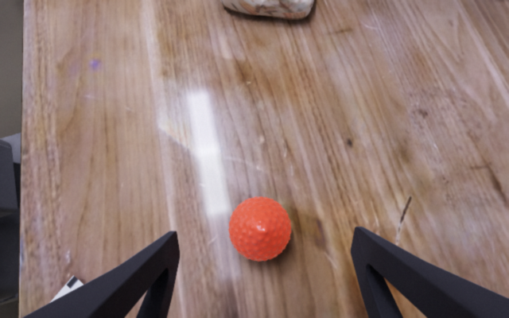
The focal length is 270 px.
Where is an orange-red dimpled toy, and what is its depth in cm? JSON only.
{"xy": [251, 239], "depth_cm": 14.4}
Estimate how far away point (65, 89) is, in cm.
22.1
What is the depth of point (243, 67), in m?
0.226
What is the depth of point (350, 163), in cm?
20.3
